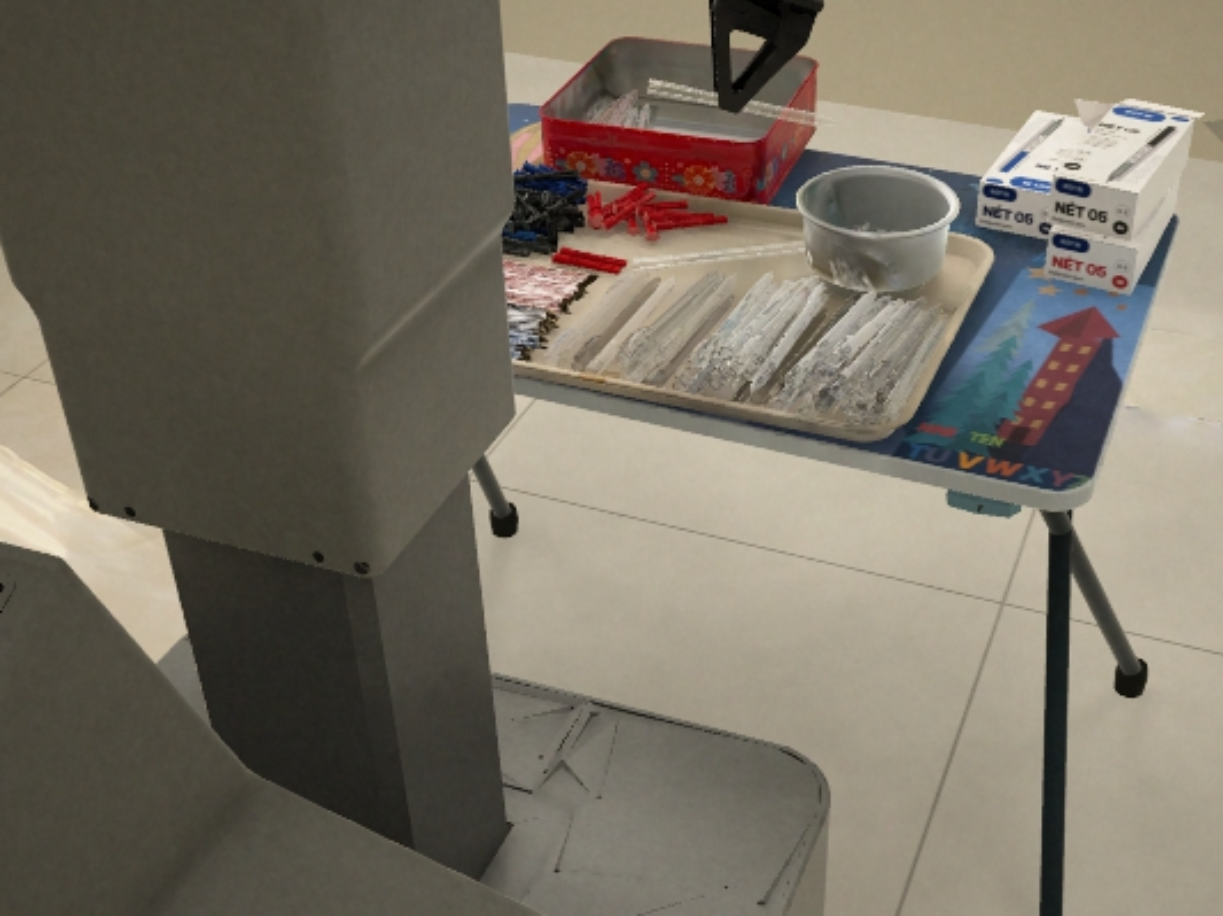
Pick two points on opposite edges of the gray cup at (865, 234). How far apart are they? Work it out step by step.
Physical span ≈ 9.8 cm
Edges: (805, 234), (947, 234)
Apparent span = 947 - 805 = 142 px
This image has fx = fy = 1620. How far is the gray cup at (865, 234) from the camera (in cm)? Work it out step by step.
Distance from the camera = focal length * physical span / apparent span = 1620 * 9.8 / 142 = 111.8 cm
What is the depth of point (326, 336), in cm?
68.2
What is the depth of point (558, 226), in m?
1.228
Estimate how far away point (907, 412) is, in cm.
100.6
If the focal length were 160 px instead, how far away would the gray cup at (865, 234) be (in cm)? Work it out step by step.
Distance from the camera = focal length * physical span / apparent span = 160 * 9.8 / 142 = 11.0 cm
